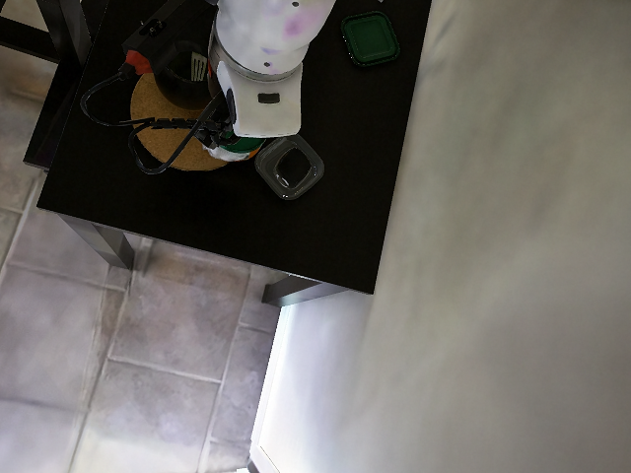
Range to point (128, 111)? Estimated at 806 mm.
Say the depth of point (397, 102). Depth: 917 mm.
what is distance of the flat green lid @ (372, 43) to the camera The camera is 918 mm from the flat green lid @ (372, 43).
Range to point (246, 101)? Somewhere near 508 mm.
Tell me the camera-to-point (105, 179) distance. About 781 mm.
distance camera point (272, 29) Approximately 436 mm.
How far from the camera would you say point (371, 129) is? Depth: 897 mm.
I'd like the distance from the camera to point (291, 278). Somewhere near 1236 mm.
